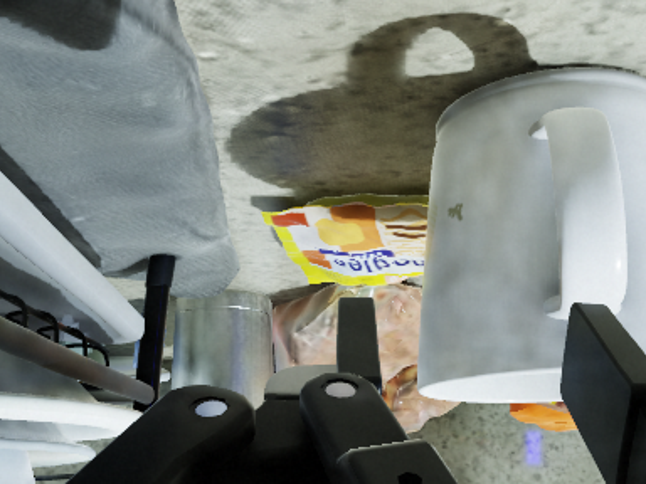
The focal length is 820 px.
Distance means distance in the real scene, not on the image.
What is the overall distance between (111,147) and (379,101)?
101 mm

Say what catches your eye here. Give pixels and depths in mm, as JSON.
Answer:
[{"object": "food packet", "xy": [310, 242], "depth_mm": 409}]

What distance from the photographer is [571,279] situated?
0.210 meters

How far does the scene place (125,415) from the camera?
311 mm

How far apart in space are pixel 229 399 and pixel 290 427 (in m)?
0.011

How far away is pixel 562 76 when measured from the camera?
26.1cm

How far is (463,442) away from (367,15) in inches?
26.86

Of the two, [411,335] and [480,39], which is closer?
[480,39]

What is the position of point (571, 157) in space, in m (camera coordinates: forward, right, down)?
(0.210, 0.065, -0.022)

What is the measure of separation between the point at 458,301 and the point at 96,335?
0.779 ft

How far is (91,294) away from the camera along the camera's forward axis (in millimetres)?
325

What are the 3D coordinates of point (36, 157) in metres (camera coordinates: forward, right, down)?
(0.308, -0.107, -0.032)

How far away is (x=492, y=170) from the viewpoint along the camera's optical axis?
258 millimetres

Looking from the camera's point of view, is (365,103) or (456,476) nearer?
(365,103)

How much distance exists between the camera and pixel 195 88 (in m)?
0.273

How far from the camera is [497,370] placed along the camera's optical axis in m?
0.235

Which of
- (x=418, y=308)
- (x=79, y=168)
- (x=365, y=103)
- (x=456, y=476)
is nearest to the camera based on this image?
(x=365, y=103)

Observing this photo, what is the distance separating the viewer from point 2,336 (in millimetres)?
251
